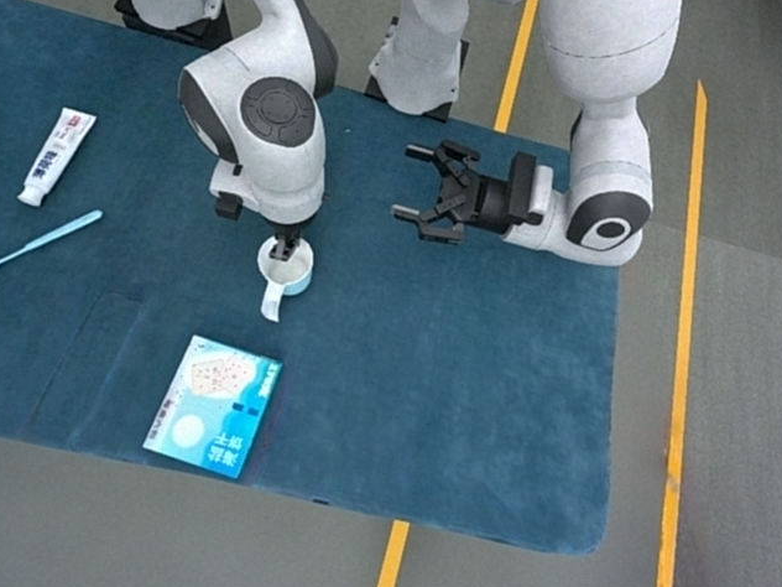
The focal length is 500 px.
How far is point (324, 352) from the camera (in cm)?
81.3
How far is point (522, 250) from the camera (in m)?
0.93
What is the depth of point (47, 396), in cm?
73.0
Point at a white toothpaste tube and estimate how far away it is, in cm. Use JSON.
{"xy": [42, 171], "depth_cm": 80.4}
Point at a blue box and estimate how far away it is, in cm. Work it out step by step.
Location: (224, 377)
Edge pixels: (169, 388), (259, 422)
Apparent size = sqrt((259 - 169)^2 + (422 - 388)^2) = 96 px
True size: about 13.8 cm
Depth = focal length * true size / apparent size = 500 * 13.8 / 96 = 71.9 cm
